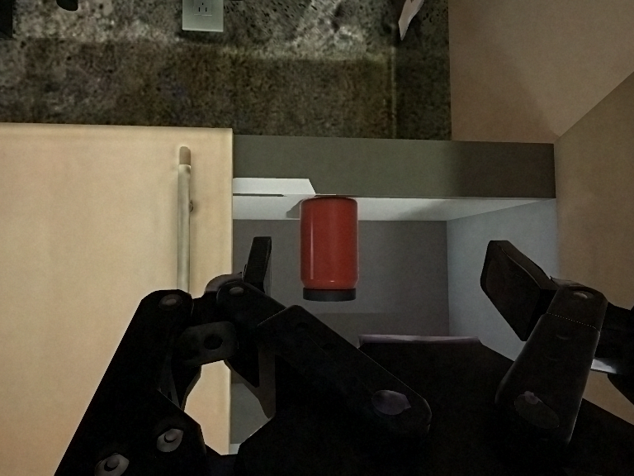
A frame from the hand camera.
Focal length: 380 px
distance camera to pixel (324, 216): 44 cm
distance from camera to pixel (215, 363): 39 cm
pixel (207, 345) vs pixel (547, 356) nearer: pixel (547, 356)
